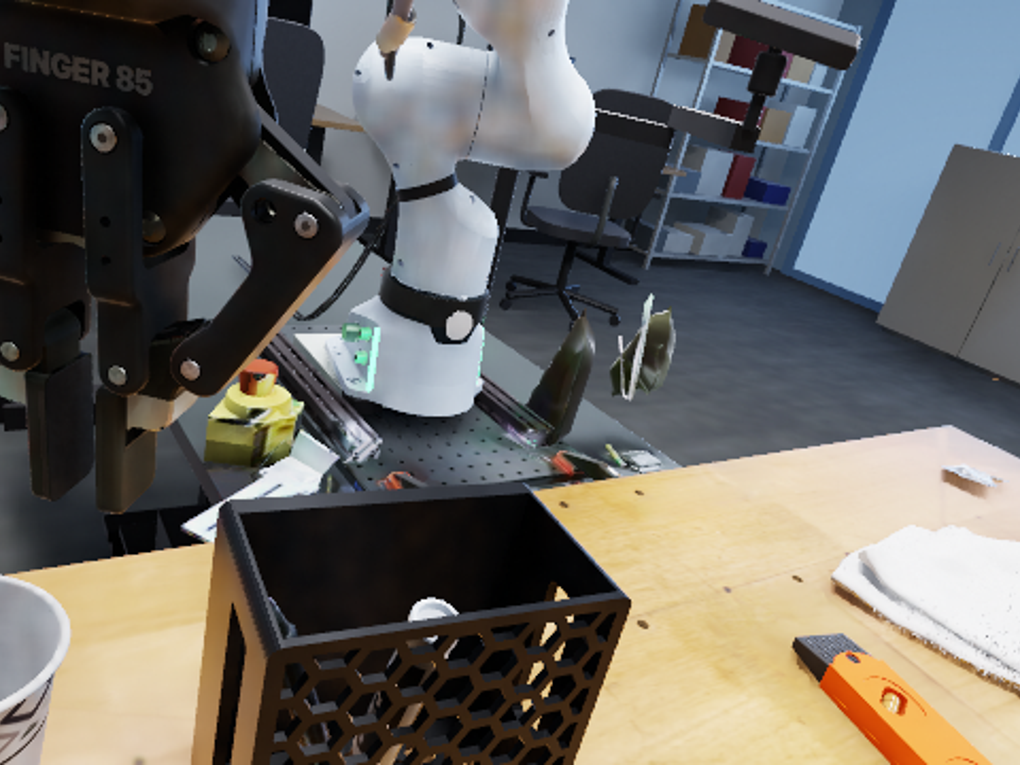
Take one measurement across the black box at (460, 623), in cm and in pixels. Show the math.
Real size: about 15.2 cm
Edge pixels: (206, 623), (624, 623)
Size in the image = 624 - 206 = 418 px
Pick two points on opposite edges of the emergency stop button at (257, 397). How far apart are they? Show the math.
Real size: about 11.2 cm
Edge pixels: (248, 467), (263, 359)
Size in the image = sqrt((263 - 248)^2 + (467 - 359)^2) = 109 px
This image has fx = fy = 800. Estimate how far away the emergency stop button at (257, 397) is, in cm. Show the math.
Depth = focal length * real size / size in the image = 800 * 11.2 / 109 = 82.2 cm
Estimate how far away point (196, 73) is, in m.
0.170
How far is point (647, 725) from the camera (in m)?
0.420
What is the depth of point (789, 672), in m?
0.483
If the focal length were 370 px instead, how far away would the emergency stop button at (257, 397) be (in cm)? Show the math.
Depth = focal length * real size / size in the image = 370 * 11.2 / 109 = 38.0 cm
